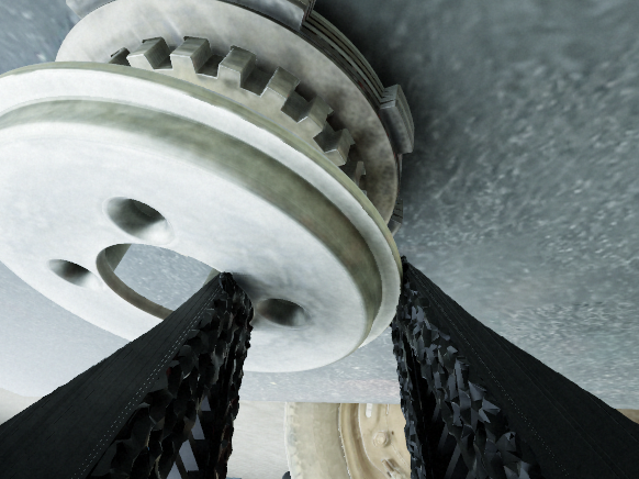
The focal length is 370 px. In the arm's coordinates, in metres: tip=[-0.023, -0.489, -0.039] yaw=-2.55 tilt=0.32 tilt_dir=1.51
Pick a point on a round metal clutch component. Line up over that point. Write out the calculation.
Round metal clutch component: at (99, 33)
Where the gripper would land: (335, 218)
Offset right in the picture ≈ -0.064 m
Offset up in the picture ≈ 0.047 m
Picture right, in the arm's axes = (cos(yaw), sin(yaw)) = (cos(-2.55), sin(-2.55)) = (-0.830, -0.558)
Picture up, in the arm's axes = (-sin(yaw), cos(yaw)) = (0.558, -0.830)
Move = offset right × picture right + offset up × picture up = -0.064 × (-0.830, -0.558) + 0.047 × (0.558, -0.830) = (0.079, -0.003) m
Target = tip + move = (-0.023, -0.489) + (0.079, -0.003) = (0.056, -0.492) m
Distance to move = √(0.079² + (-0.003)²) = 0.079 m
Lined up already (within 0.02 m)? 0.079 ≥ 0.02, so no
